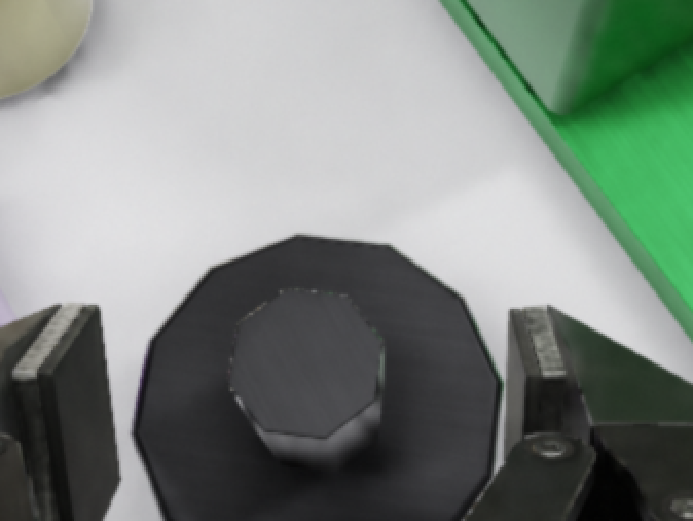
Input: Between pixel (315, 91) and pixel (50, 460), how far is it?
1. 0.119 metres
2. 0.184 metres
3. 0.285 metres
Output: 1.
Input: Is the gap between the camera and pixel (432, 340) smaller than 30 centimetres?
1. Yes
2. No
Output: 1.
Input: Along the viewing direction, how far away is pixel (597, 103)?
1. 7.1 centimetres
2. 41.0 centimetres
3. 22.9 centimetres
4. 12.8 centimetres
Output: 3.
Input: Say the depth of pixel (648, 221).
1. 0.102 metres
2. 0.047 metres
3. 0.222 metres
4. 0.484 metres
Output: 3.
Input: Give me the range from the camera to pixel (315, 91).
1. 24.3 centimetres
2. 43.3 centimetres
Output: 1.
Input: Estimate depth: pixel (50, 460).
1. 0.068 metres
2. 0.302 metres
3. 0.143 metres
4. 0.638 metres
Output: 3.
